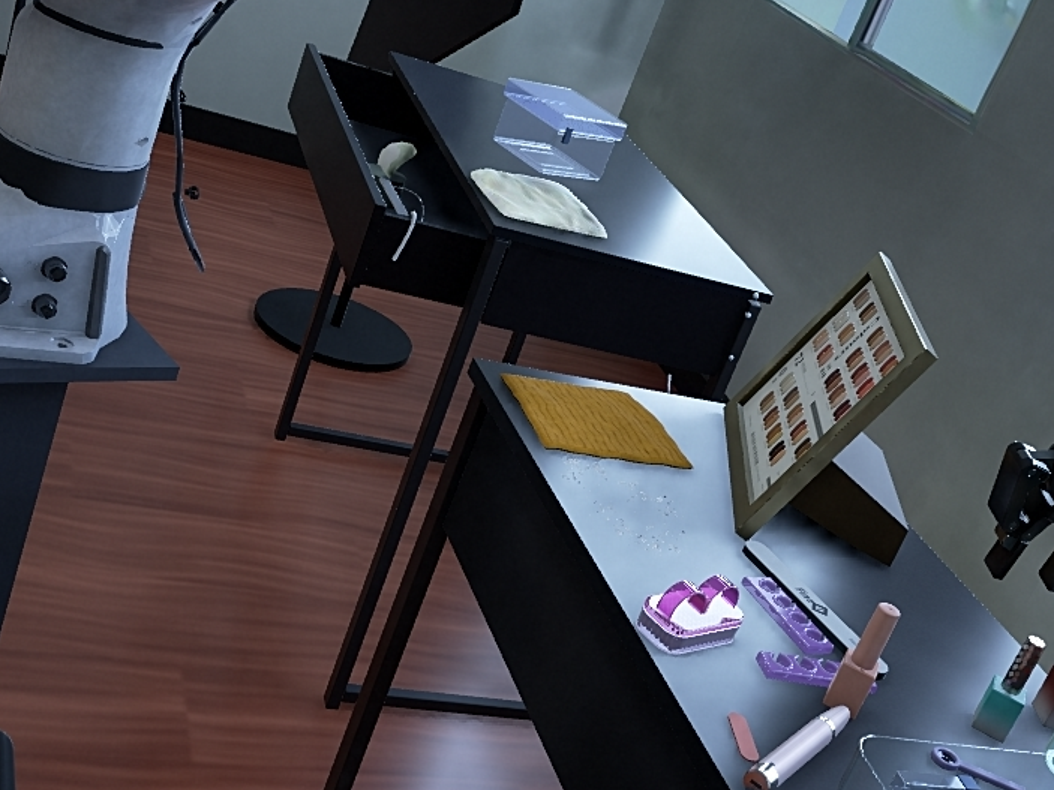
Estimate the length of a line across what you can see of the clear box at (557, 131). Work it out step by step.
Physical size ≈ 16.7 cm
Edge pixels: (500, 118), (614, 144)
Size in the image = √((614 − 500)² + (144 − 118)²) = 117 px
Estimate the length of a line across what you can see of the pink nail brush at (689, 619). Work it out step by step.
Physical size ≈ 5.2 cm
Edge pixels: (682, 581), (696, 650)
Size in the image = √((696 − 682)² + (650 − 581)²) = 70 px
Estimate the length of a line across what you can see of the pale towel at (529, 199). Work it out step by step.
Physical size ≈ 15.9 cm
Edge pixels: (478, 186), (593, 215)
Size in the image = √((593 − 478)² + (215 − 186)²) = 119 px
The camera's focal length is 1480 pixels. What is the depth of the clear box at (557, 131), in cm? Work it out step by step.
Distance from the camera = focal length × physical size / size in the image = 1480 × 16.7 / 117 = 211.2 cm
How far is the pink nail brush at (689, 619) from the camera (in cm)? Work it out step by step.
Distance from the camera = focal length × physical size / size in the image = 1480 × 5.2 / 70 = 109.9 cm
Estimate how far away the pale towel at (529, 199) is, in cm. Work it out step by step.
Distance from the camera = focal length × physical size / size in the image = 1480 × 15.9 / 119 = 197.7 cm
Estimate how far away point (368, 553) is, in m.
2.428
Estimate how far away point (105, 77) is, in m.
1.022
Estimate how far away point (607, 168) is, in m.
2.244
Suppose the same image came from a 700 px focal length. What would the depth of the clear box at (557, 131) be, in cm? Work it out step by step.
Distance from the camera = focal length × physical size / size in the image = 700 × 16.7 / 117 = 99.9 cm
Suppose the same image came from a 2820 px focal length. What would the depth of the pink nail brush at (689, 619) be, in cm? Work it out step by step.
Distance from the camera = focal length × physical size / size in the image = 2820 × 5.2 / 70 = 209.5 cm
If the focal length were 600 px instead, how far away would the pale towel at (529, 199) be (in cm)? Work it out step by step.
Distance from the camera = focal length × physical size / size in the image = 600 × 15.9 / 119 = 80.2 cm
